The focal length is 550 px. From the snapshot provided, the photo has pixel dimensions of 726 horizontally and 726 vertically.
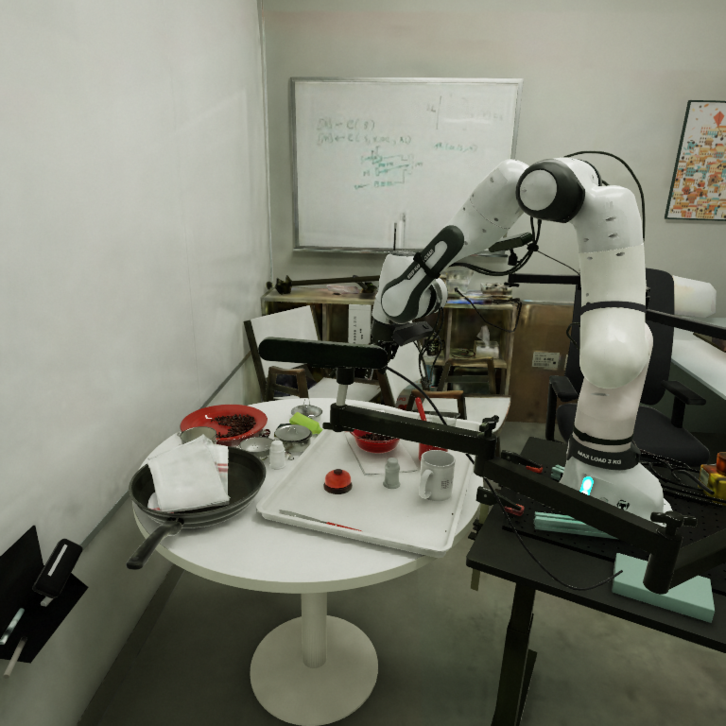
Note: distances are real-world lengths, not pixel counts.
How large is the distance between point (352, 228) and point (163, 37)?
1.588m

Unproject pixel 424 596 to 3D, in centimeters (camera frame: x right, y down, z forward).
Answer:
(22.8, 86.3, 201.1)

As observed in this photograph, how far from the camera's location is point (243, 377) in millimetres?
2806

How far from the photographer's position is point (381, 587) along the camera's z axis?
6.734 feet

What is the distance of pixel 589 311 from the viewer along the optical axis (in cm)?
100.4

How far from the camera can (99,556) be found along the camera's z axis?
4.881 feet

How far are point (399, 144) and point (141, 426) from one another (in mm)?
2128

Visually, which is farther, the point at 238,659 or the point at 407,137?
the point at 407,137

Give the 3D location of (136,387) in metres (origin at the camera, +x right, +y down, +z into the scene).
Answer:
(-0.681, 0.073, 1.640)

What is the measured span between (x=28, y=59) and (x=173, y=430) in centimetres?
118.4

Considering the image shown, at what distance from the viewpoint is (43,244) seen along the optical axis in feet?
3.897

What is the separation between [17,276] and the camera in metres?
1.110

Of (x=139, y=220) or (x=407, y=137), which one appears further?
(x=407, y=137)

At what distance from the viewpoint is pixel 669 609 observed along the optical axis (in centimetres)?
91.1

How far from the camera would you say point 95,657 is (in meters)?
1.486

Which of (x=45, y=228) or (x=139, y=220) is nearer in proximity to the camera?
(x=45, y=228)

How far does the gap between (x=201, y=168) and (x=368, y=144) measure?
122.9cm
